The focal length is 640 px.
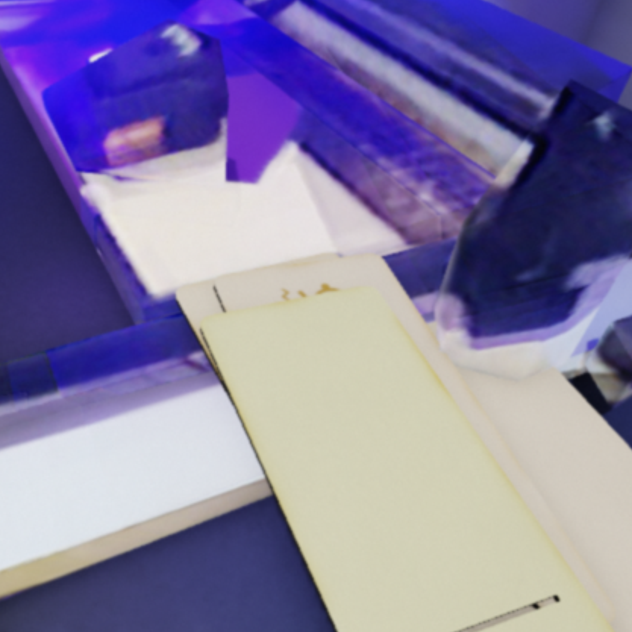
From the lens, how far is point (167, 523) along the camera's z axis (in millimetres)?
250

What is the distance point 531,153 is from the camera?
31.9 cm

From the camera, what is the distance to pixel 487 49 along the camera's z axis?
411mm

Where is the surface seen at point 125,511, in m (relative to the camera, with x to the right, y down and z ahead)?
(-0.076, 0.077, 0.240)

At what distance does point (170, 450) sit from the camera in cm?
26.7

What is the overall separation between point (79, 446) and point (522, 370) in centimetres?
20.9

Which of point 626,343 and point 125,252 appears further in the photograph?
point 125,252

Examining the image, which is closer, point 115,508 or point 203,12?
point 115,508

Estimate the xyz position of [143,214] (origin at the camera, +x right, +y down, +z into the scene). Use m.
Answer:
(-0.108, -0.062, 0.402)

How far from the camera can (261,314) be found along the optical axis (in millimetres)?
317

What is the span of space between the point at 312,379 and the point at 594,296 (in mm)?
132

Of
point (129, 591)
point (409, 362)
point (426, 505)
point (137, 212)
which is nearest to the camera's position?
point (129, 591)

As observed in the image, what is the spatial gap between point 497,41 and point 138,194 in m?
0.230

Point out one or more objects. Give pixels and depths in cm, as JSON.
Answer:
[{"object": "pale yellow notched panel", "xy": [402, 534], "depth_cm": 24.6}, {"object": "white rectangular slab", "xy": [61, 473], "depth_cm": 24.9}]

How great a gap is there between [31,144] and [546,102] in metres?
0.372

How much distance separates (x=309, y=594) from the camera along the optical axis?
9.67 inches

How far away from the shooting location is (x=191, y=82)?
34.0 cm

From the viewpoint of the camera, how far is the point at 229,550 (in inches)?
10.05
